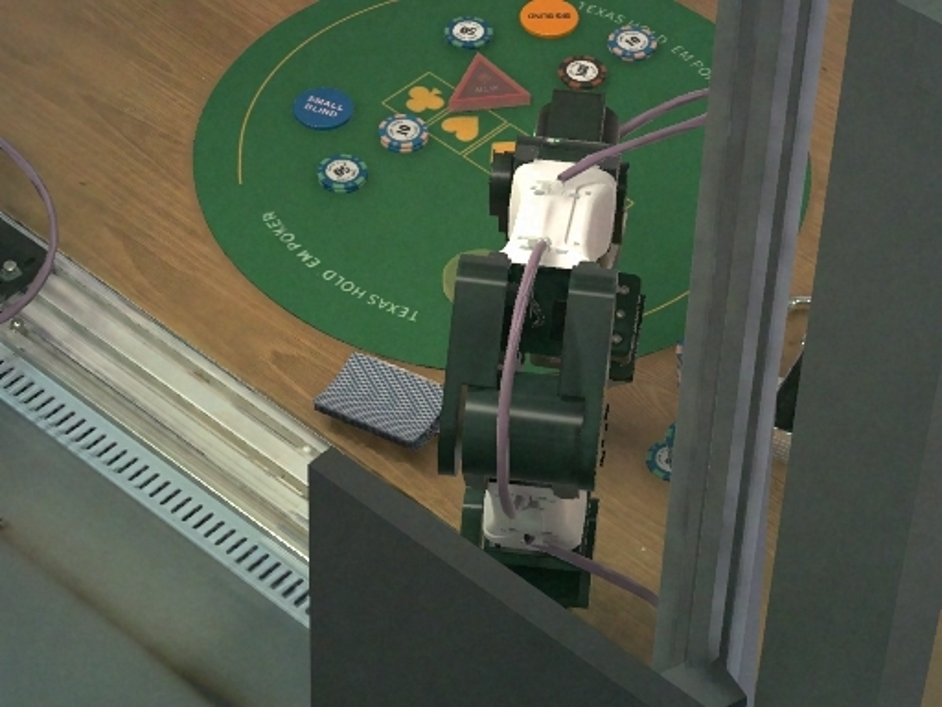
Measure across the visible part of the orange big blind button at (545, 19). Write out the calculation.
Real size ≈ 4.7 cm
Opposite edges: (521, 19), (577, 19)
Size in the image = 577 - 521 = 56 px
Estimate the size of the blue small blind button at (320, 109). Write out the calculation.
Real size ≈ 4.8 cm
Opposite edges: (292, 109), (352, 109)
Size in the image = 352 - 292 = 60 px
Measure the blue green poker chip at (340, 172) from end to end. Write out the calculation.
Real size ≈ 4.0 cm
Opposite edges: (316, 172), (367, 172)
Size in the image = 367 - 316 = 51 px
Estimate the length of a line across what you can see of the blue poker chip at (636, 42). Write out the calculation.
Real size ≈ 3.9 cm
Opposite edges: (609, 42), (656, 42)
Size in the image = 656 - 609 = 47 px
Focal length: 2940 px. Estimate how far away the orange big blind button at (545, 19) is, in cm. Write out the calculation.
Distance = focal length · real size / size in the image = 2940 · 4.7 / 56 = 246.8 cm
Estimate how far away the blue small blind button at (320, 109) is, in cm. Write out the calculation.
Distance = focal length · real size / size in the image = 2940 · 4.8 / 60 = 235.2 cm
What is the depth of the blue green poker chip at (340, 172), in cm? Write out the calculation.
Distance = focal length · real size / size in the image = 2940 · 4.0 / 51 = 230.6 cm
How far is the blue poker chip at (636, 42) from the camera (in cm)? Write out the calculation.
Distance = focal length · real size / size in the image = 2940 · 3.9 / 47 = 244.0 cm
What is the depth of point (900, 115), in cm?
103.6
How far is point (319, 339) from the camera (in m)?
2.193
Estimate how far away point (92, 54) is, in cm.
241.8
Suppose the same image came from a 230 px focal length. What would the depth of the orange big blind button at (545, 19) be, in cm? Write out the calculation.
Distance = focal length · real size / size in the image = 230 · 4.7 / 56 = 19.3 cm
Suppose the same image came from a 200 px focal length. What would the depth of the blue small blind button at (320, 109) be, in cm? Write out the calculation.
Distance = focal length · real size / size in the image = 200 · 4.8 / 60 = 16.0 cm
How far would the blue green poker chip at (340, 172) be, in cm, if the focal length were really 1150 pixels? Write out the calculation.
Distance = focal length · real size / size in the image = 1150 · 4.0 / 51 = 90.2 cm
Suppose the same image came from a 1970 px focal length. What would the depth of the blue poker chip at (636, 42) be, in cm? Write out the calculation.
Distance = focal length · real size / size in the image = 1970 · 3.9 / 47 = 163.5 cm
